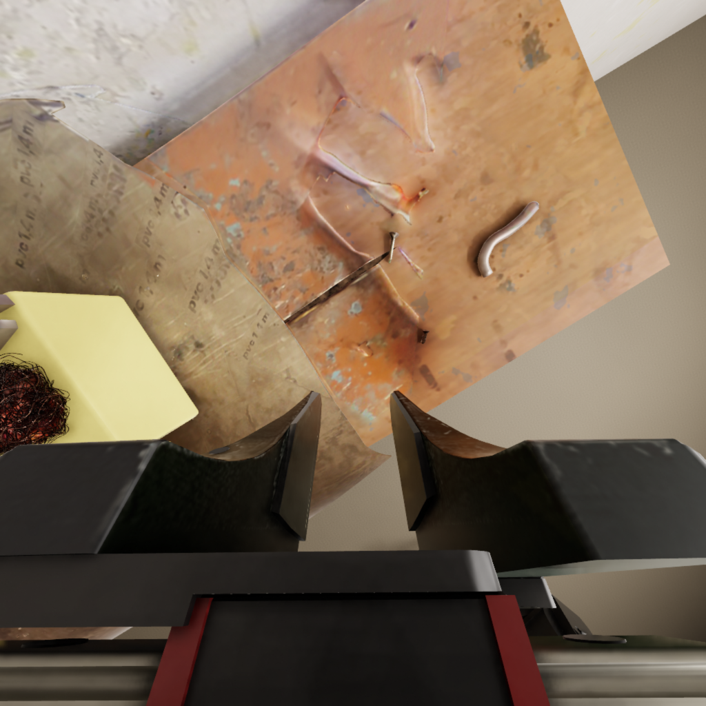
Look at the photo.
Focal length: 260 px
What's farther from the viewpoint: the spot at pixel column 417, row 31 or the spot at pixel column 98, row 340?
the spot at pixel column 417, row 31
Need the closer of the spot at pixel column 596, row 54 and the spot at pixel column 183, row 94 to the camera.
the spot at pixel column 183, row 94
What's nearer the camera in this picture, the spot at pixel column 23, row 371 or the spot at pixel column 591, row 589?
the spot at pixel column 23, row 371
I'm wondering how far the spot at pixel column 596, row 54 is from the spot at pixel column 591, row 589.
81.7 inches
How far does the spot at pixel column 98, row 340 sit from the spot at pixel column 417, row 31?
14.3 inches
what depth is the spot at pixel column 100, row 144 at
9.8 inches
